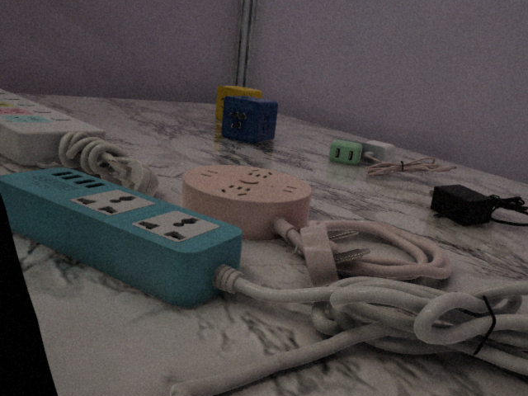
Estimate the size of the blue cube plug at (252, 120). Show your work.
Physical size ≈ 8.1 cm
Edge pixels: (222, 116), (276, 123)
Size in the image = √((276 − 222)² + (123 − 116)²) = 54 px
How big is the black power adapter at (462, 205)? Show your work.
Physical size ≈ 6.8 cm
Edge pixels: (429, 191), (490, 218)
Size in the image = √((490 − 429)² + (218 − 191)²) = 67 px
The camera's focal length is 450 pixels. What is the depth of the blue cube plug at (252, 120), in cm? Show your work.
Distance from the camera = focal length × physical size ÷ size in the image = 450 × 8.1 ÷ 54 = 67.5 cm
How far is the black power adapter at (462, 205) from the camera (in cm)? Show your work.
Distance from the camera = focal length × physical size ÷ size in the image = 450 × 6.8 ÷ 67 = 45.7 cm
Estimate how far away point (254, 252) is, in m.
0.30
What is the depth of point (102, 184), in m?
0.29
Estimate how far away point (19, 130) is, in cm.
39.4
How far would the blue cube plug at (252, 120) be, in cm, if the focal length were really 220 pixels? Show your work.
Distance from the camera = focal length × physical size ÷ size in the image = 220 × 8.1 ÷ 54 = 33.0 cm
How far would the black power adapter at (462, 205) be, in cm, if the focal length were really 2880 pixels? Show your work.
Distance from the camera = focal length × physical size ÷ size in the image = 2880 × 6.8 ÷ 67 = 292.3 cm
